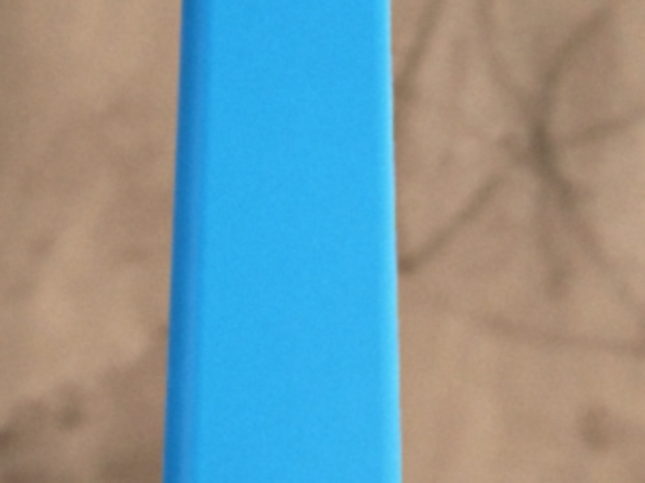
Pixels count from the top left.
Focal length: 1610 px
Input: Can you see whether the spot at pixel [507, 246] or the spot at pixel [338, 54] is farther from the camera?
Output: spot at pixel [507, 246]
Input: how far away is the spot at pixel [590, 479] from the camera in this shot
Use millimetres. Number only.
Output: 193
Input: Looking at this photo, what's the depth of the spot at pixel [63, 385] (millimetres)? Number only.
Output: 193
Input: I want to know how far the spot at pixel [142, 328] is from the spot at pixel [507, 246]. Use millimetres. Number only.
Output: 48
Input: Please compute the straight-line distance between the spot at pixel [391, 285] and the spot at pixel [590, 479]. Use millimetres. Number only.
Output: 70
